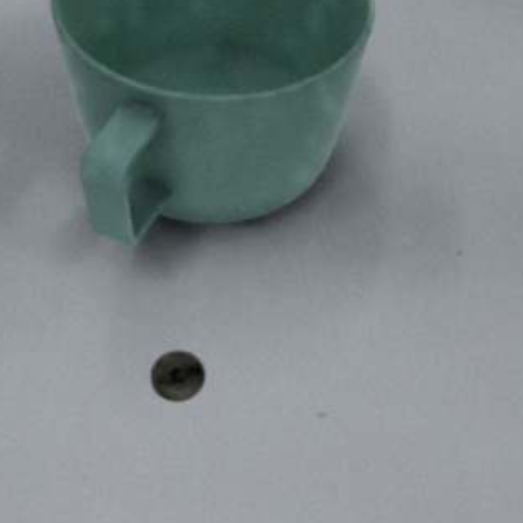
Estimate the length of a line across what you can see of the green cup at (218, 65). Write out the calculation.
Actual size ≈ 11.1 cm
Edges: (71, 90), (368, 40)
Size in pixels = √((368 − 71)² + (90 − 40)²) = 301 px
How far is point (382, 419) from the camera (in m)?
0.27
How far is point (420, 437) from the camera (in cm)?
26.5
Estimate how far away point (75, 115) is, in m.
0.36
